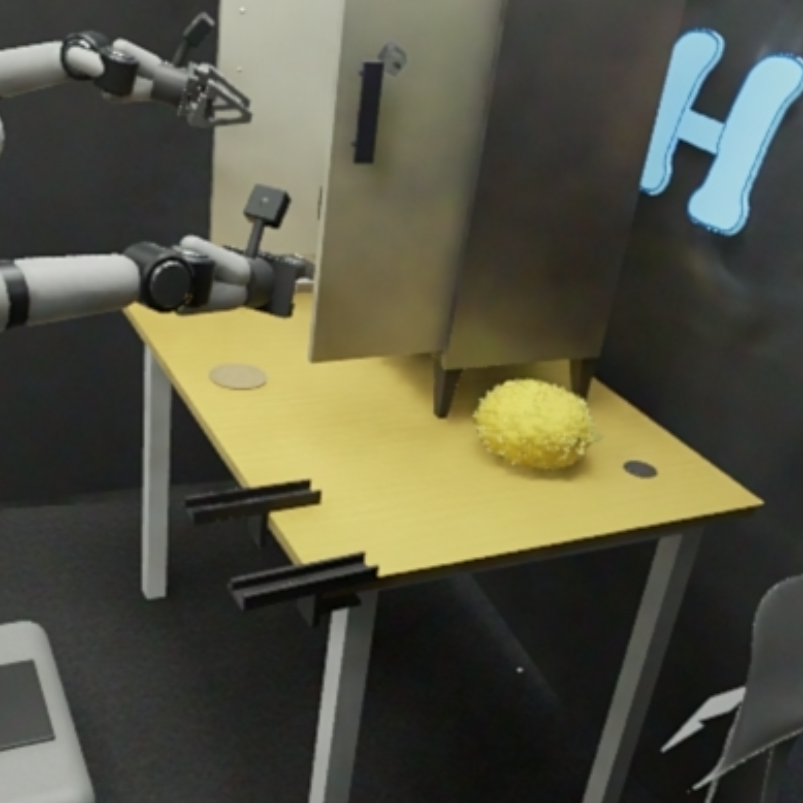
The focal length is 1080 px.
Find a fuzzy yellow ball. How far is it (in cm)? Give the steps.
Location: (517, 432)
Endpoints: (477, 410), (598, 440)
Size in the image = √((598 − 477)² + (440 − 410)²) = 125 px
Real size ≈ 17.8 cm
Depth = focal length × real size / size in the image = 1080 × 17.8 / 125 = 153.8 cm
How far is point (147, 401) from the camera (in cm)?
215.6
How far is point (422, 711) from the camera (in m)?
2.172
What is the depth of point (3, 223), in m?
2.244
